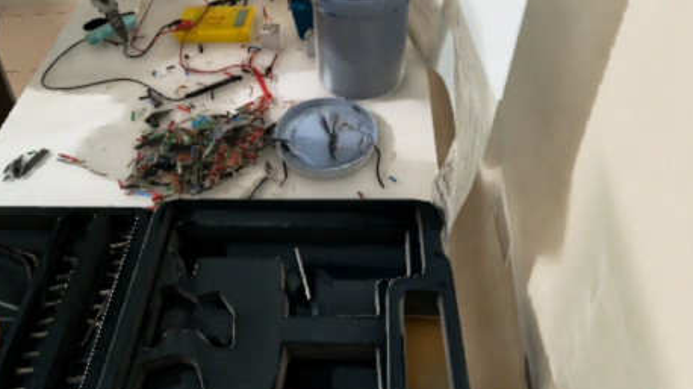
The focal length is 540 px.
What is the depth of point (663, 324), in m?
0.310
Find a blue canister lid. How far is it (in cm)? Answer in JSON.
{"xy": [300, 118], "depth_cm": 76.9}
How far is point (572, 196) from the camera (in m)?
0.428
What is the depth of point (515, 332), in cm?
62.4
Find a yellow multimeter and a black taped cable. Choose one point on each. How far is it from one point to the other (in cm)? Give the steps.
Yellow multimeter: pixel (217, 20), depth: about 91.6 cm
Black taped cable: pixel (233, 2), depth: about 96.2 cm
Offset in the image plane: about 5.1 cm
Depth offset = 96.2 - 91.6 = 4.6 cm
Distance = sqrt(offset in the image plane^2 + depth offset^2) = sqrt(5.1^2 + 4.6^2) = 6.9 cm
